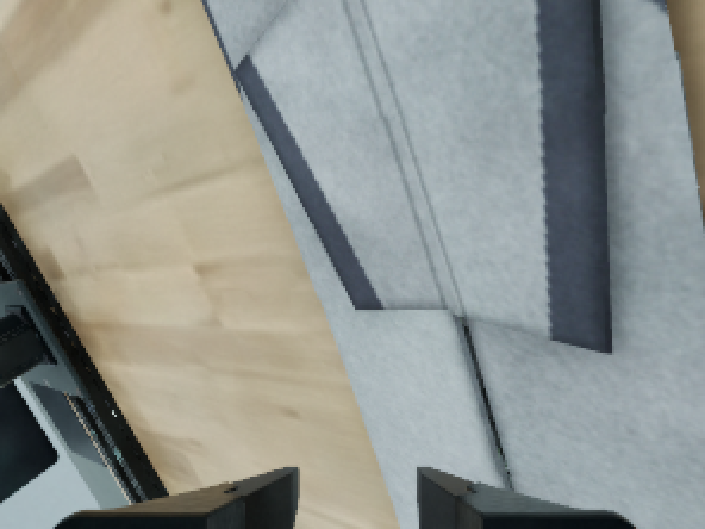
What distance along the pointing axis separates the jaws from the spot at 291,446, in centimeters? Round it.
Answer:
About 19 cm, forward only.
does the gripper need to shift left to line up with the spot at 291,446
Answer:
yes
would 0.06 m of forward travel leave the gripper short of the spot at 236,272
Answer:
yes
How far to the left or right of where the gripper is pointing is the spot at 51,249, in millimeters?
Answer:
275 mm to the left, more or less.
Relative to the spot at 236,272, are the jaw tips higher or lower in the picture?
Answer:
The jaw tips are lower in the picture.
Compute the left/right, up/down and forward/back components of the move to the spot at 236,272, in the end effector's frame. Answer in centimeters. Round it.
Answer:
Move the gripper 7 cm to the left, 4 cm up and 15 cm forward.
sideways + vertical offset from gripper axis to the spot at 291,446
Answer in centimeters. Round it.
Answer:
The in-plane displacement from the gripper axis to the spot at 291,446 amounts to 5 cm to the left and 8 cm down.
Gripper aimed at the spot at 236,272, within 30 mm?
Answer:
no
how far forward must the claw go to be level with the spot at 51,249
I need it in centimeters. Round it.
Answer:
Something like 34 cm.
